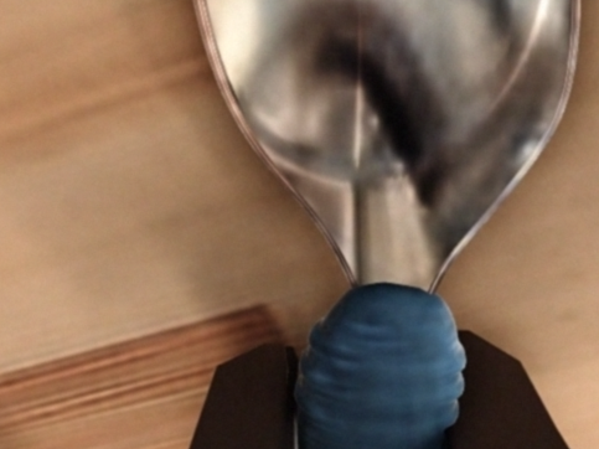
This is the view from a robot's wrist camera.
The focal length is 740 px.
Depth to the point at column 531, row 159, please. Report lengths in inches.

2.8 inches

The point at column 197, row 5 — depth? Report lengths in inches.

2.6 inches

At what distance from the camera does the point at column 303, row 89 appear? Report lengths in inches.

2.8 inches

